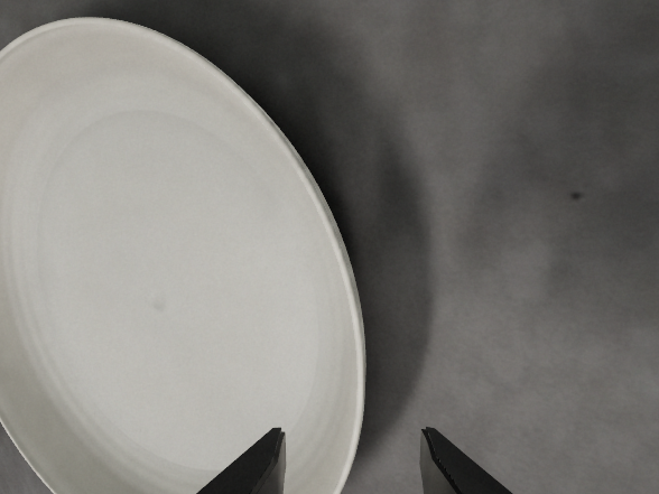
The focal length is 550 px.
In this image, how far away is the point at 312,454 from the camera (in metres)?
0.185

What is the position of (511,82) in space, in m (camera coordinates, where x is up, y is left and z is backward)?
(0.042, -0.046, -0.141)

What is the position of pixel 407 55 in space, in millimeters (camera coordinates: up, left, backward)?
(53, -21, -152)

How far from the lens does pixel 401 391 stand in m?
0.175

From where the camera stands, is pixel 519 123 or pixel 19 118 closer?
pixel 519 123

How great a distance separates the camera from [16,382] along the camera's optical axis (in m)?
0.248

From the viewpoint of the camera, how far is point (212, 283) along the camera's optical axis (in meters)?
0.197

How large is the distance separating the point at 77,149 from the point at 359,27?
124 millimetres

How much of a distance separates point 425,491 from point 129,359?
154 millimetres

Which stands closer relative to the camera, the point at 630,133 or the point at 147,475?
the point at 630,133

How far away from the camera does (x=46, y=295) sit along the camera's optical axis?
246 millimetres

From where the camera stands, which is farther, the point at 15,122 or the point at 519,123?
the point at 15,122

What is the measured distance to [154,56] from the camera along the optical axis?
0.173 metres

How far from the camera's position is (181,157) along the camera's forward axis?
0.191 metres

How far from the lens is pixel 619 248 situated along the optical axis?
137 millimetres

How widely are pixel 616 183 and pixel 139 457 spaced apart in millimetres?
212

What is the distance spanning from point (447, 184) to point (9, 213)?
0.191 meters

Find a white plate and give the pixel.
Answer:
[157, 249]
